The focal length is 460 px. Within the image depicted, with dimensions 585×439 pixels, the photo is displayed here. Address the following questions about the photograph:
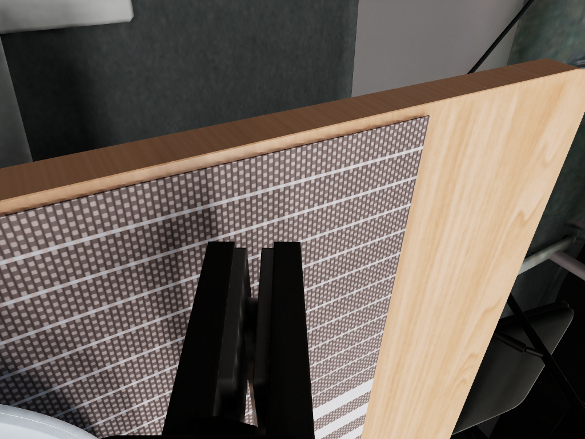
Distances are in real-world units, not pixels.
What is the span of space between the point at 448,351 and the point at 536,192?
11.5 cm

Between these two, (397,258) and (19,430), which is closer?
(19,430)

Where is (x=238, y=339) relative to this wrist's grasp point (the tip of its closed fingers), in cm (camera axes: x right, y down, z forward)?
(-0.2, 0.9, -2.7)

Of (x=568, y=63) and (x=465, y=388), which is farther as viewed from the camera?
(x=568, y=63)

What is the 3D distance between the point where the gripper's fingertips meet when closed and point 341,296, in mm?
81

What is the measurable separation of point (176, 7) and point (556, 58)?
3.537 feet

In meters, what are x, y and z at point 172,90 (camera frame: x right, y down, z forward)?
(-0.201, -0.217, 0.778)

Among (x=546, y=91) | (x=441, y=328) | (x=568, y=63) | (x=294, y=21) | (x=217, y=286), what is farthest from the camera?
(x=568, y=63)

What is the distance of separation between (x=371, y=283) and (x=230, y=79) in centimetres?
69.2

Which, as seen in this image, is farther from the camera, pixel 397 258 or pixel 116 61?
pixel 116 61

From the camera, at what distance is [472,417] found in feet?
4.056

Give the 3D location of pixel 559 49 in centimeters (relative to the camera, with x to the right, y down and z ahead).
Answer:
(72.9, -46.5, 126.7)

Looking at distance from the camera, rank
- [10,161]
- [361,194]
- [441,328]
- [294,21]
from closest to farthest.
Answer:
[361,194]
[10,161]
[441,328]
[294,21]

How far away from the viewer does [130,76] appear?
28.83 inches

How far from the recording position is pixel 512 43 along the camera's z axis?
1154 millimetres

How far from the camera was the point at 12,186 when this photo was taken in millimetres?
114

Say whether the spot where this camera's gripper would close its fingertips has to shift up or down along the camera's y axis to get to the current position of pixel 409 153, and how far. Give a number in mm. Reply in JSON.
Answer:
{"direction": "up", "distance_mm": 41}

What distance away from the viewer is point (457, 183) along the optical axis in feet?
0.660

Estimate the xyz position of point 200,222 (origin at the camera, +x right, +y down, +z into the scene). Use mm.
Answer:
(-27, 1, 138)

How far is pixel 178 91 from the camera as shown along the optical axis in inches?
30.86

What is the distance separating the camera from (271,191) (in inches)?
5.75

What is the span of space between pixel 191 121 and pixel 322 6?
0.317 m

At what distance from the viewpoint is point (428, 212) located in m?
0.202

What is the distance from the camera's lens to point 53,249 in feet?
0.390

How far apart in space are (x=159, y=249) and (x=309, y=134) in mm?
57

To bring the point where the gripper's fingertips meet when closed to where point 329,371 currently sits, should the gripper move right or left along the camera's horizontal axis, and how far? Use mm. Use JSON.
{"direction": "right", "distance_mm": 28}

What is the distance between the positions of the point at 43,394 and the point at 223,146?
0.094 metres
